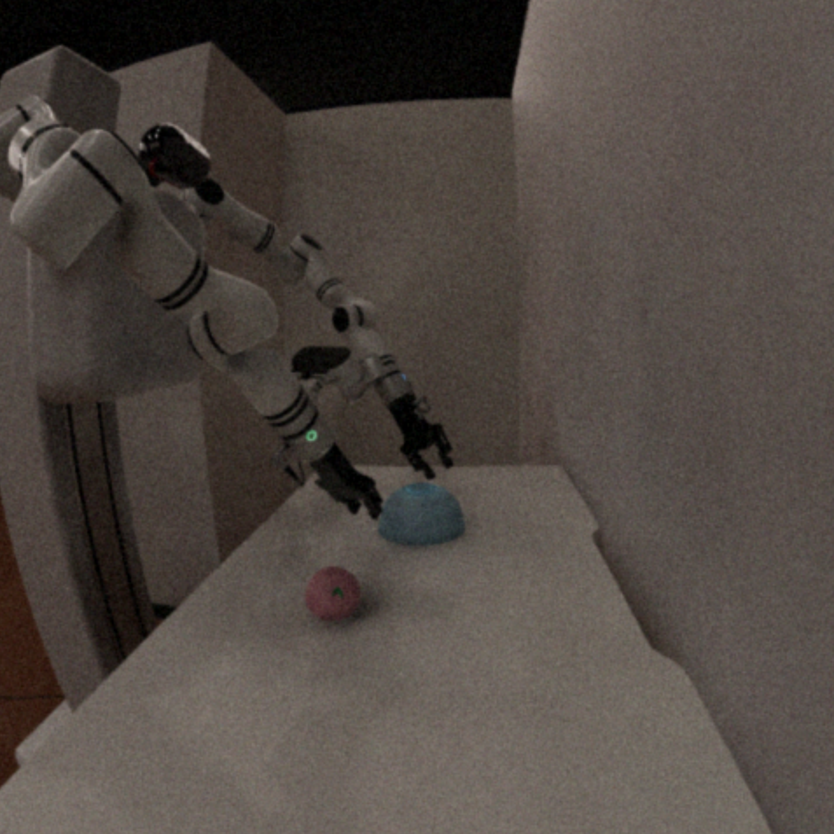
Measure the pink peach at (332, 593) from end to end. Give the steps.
True size ~ 6.4 cm
Opposite edges: (305, 593), (360, 593)
Size in pixels = 360 - 305 = 55 px
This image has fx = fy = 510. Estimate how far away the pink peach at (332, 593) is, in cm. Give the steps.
Distance = focal length * true size / size in pixels = 510 * 6.4 / 55 = 59.3 cm
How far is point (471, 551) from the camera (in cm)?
76.3
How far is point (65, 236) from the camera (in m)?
0.296
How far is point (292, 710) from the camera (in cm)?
40.6
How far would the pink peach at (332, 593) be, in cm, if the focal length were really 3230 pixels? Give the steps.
Distance = focal length * true size / size in pixels = 3230 * 6.4 / 55 = 375.9 cm
